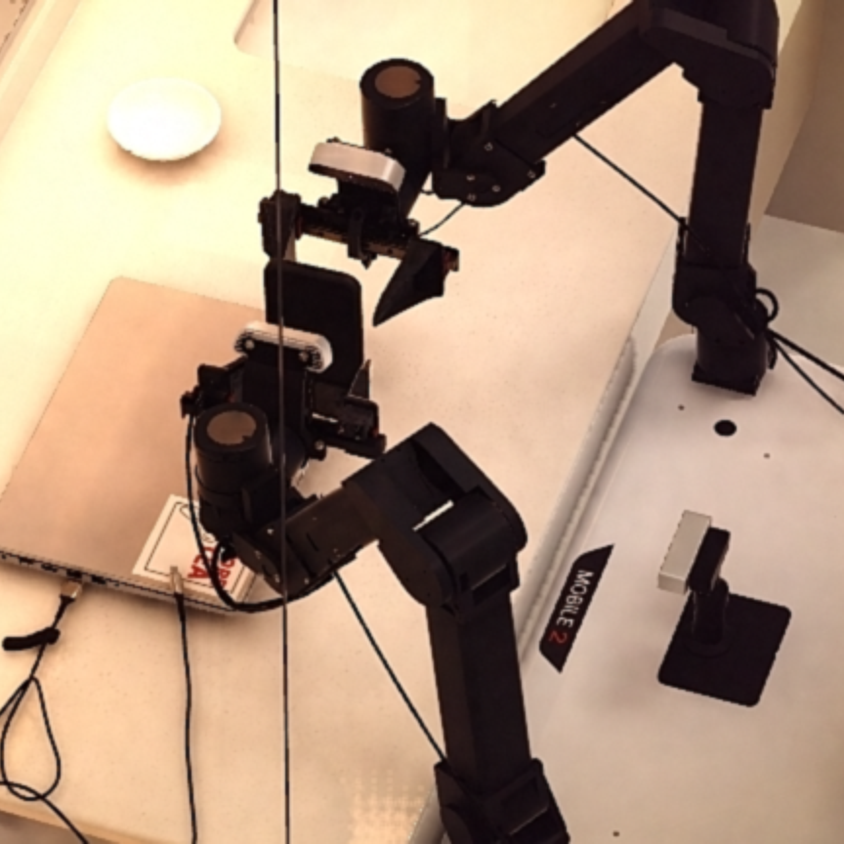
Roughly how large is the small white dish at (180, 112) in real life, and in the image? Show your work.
True size ~ 9.9 cm
Edges: (107, 119), (220, 119)
Size in pixels = 220 - 107 = 113 px
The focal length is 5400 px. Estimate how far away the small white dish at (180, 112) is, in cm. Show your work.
Depth = focal length * true size / size in pixels = 5400 * 9.9 / 113 = 473.1 cm
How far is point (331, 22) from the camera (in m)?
4.879
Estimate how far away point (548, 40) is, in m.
4.856
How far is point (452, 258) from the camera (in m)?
4.396
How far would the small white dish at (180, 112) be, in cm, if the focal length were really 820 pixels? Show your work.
Depth = focal length * true size / size in pixels = 820 * 9.9 / 113 = 71.8 cm
